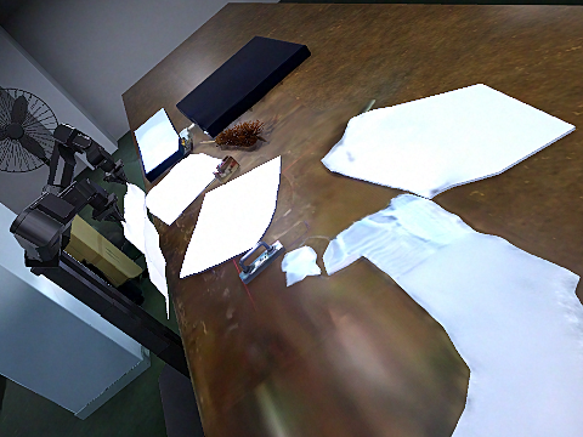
I'm checking: the surface at (213, 228) further than 4.6 m from the camera? (yes/no)
No.
Does the small white cloth offcut at (303, 262) fall at a range of less than 0.89 m from the camera? (yes/no)
No.
How far away from the viewer does the black rectangular slab at (228, 97) sit? (Unit: m)
Maybe 2.88 m.
